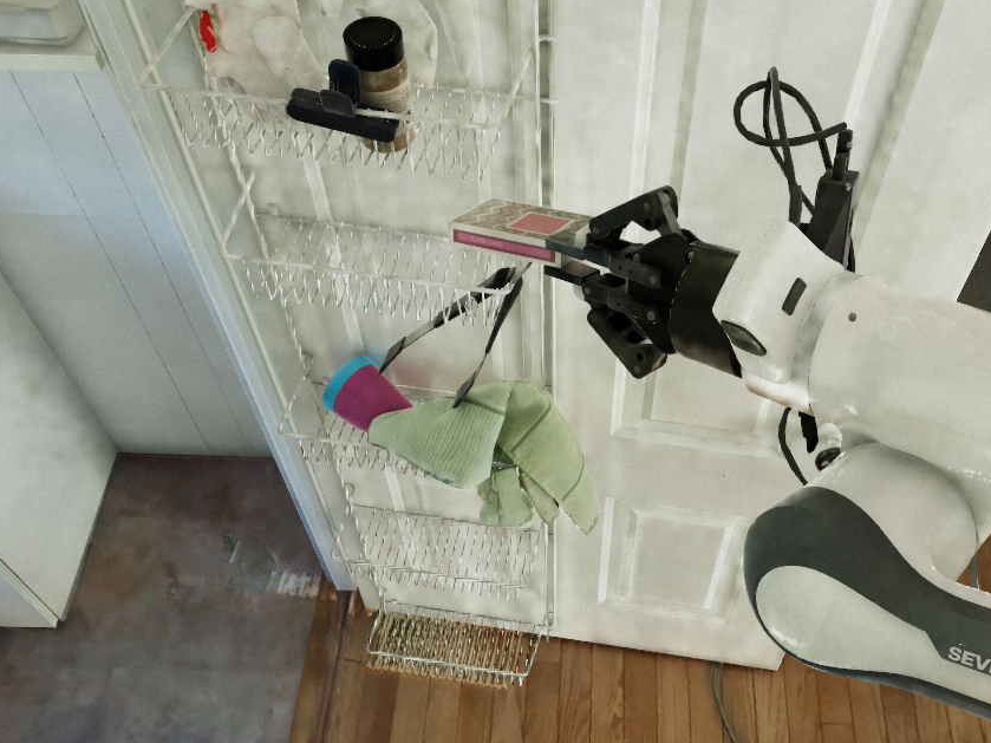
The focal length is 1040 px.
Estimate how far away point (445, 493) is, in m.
1.525
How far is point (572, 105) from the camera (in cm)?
90.7
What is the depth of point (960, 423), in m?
0.530
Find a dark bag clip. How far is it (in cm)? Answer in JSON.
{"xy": [343, 111], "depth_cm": 77.5}
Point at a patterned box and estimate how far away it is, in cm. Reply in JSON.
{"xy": [513, 240], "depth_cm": 73.6}
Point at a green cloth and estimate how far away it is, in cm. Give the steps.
Location: (529, 422)
Endpoints: (372, 444), (585, 460)
Size in pixels = sqrt((585 - 372)^2 + (460 - 444)^2) = 214 px
True size: about 24.6 cm
Depth = focal length * true size / size in pixels = 1040 * 24.6 / 214 = 119.6 cm
